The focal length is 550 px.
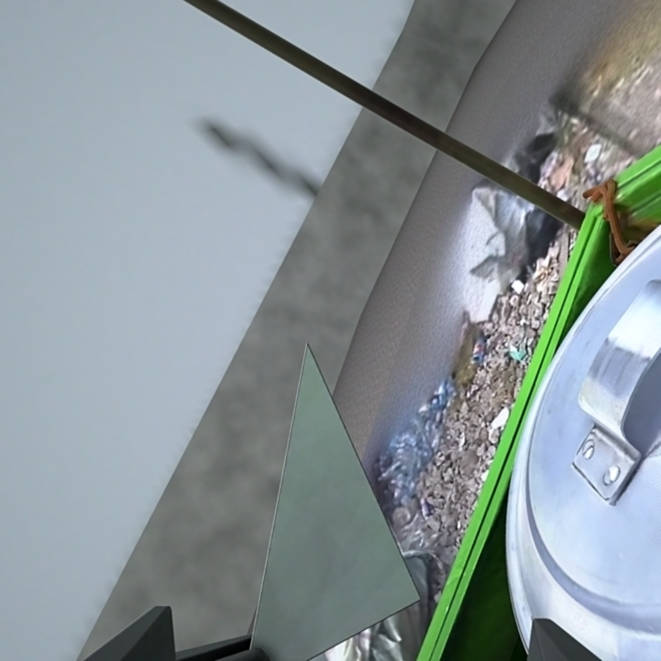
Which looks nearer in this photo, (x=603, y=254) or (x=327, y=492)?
(x=327, y=492)

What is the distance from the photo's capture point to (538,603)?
24.8cm

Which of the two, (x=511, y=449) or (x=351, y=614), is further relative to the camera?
(x=511, y=449)

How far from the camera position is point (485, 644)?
356 mm

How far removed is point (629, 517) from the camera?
0.205 metres

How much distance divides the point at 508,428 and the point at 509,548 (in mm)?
120

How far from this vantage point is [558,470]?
26.2cm

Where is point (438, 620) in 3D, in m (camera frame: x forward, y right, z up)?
(0.372, 0.073, -0.197)

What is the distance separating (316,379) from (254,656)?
86 millimetres

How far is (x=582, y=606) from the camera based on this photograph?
212 millimetres

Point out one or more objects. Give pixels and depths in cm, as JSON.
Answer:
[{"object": "orange-brown string", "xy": [610, 209], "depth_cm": 41.7}]

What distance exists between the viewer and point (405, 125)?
0.467m

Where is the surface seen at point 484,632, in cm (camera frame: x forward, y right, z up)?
(35.7, 10.0, -19.6)

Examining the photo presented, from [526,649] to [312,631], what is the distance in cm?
13.7

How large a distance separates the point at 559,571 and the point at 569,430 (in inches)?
2.70

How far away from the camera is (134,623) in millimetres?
91

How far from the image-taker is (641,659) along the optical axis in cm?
18.1
